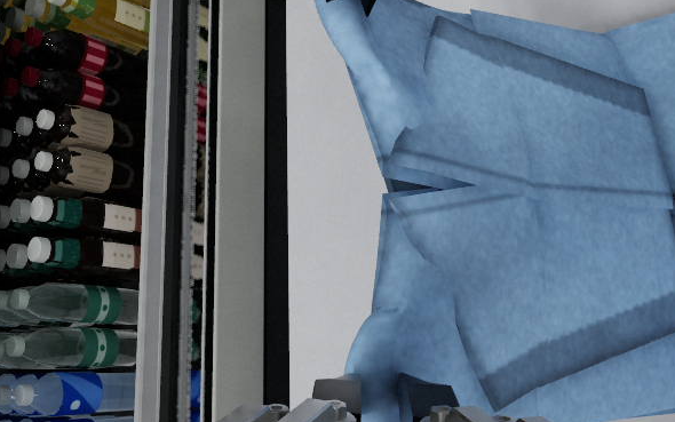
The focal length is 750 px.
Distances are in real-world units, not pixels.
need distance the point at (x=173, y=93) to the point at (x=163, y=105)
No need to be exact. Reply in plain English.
Around 0.04 metres, point to point.

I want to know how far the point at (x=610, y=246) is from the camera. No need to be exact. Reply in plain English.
The point at (x=610, y=246) sits about 0.30 metres away.

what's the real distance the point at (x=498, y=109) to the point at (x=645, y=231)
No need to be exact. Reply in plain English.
approx 0.08 metres

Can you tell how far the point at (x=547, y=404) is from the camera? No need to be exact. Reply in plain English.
Depth: 0.28 metres.

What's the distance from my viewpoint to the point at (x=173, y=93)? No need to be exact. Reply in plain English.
Close to 1.32 metres.

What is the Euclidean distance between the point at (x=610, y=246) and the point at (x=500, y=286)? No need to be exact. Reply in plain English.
Best guess: 0.06 metres.

